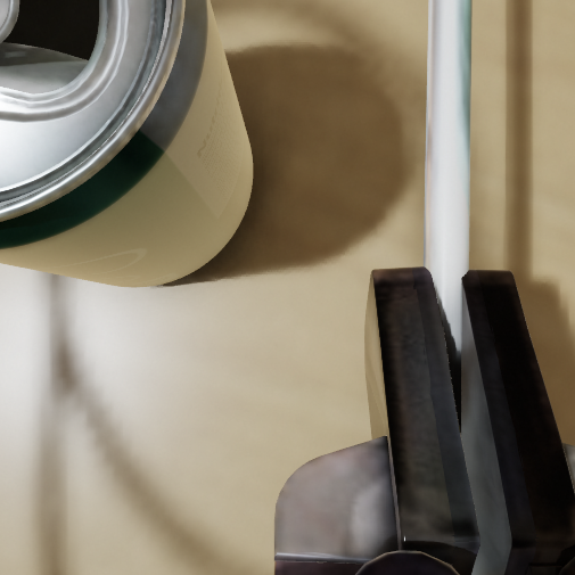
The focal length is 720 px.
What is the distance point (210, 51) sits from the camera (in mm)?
91

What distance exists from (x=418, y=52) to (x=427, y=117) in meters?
0.10

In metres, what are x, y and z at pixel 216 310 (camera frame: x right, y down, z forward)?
(-0.018, 0.006, 0.183)

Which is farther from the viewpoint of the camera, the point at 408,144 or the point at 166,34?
the point at 408,144

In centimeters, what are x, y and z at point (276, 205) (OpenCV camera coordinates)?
(-0.3, -2.1, 18.4)

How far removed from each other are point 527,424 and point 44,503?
14.0 cm

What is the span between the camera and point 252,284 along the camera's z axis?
18.3cm

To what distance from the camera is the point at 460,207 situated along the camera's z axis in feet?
0.30

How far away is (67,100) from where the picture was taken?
0.08m

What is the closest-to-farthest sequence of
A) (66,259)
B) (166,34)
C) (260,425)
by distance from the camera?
(166,34), (66,259), (260,425)

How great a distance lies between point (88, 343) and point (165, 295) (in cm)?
2.2

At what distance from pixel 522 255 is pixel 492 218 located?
0.01 meters

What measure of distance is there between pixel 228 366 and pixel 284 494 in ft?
0.36

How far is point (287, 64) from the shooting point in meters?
0.19

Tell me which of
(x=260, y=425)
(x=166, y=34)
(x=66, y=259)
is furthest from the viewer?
(x=260, y=425)

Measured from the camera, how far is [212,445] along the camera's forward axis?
18.2cm

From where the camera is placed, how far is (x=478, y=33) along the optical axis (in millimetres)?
185

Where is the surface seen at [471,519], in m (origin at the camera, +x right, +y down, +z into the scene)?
(0.017, 0.021, 0.068)

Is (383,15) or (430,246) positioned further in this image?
(383,15)

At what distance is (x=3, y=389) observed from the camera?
0.18 metres

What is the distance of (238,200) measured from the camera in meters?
0.16

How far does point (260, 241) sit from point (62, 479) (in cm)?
7.5
